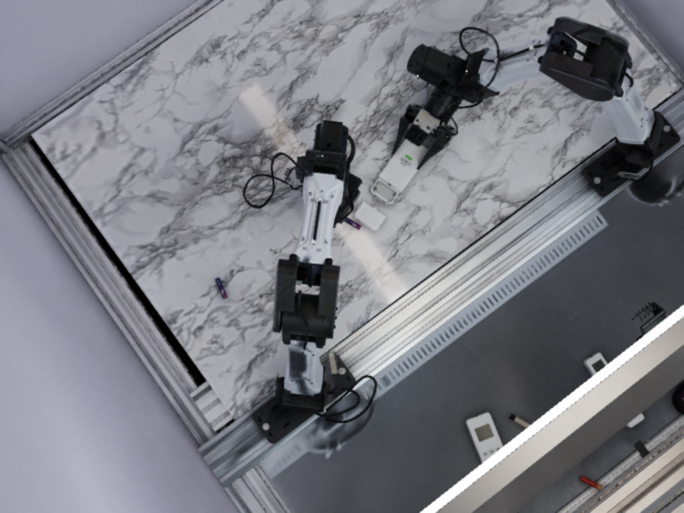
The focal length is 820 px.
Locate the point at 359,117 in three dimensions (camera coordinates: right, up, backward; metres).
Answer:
(0.035, 0.280, -1.652)

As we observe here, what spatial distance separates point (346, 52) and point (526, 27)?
372mm

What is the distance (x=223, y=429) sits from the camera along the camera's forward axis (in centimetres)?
156.4

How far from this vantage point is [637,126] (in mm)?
1429

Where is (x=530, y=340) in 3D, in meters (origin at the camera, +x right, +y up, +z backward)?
(0.363, -0.162, -1.586)

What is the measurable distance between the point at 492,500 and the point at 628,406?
16.4cm

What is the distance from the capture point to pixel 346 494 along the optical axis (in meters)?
1.546

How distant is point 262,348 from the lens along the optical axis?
158.6 cm

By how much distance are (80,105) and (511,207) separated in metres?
0.886

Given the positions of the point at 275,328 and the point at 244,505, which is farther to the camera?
the point at 244,505

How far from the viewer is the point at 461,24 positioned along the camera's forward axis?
168.0cm

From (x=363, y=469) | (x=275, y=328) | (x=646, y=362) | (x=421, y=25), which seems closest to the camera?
(x=646, y=362)

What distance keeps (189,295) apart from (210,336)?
9.1 cm

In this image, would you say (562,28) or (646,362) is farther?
(562,28)

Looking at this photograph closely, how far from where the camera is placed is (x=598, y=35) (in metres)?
1.283

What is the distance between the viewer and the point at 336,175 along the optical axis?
4.244ft

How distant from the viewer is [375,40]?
1.676 metres

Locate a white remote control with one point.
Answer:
(406,153)
